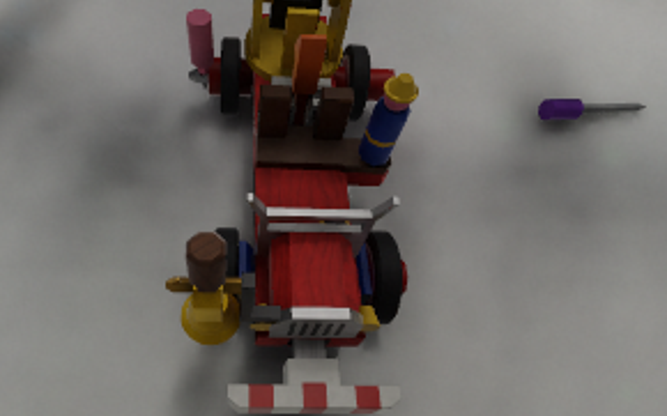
- camera depth of the spot at (454, 47) (cm): 39.9
- depth of the bumper at (304, 391) (cm): 19.2
- farther from viewpoint the yellow toy at (215, 325) vs the seat at (274, 139): seat
- line length the bumper at (304, 391) to the chassis at (295, 263) (cm): 5.3
- the yellow toy at (215, 325) to the turntable at (279, 28) straight line (cm): 20.1
- spatial distance the seat at (274, 139) to the firefighter at (396, 95) (cm): 6.9
- range to the chassis at (295, 263) (cm): 19.6
- depth order the spot at (242, 339) vs the turntable at (279, 28) - farther: turntable at (279, 28)
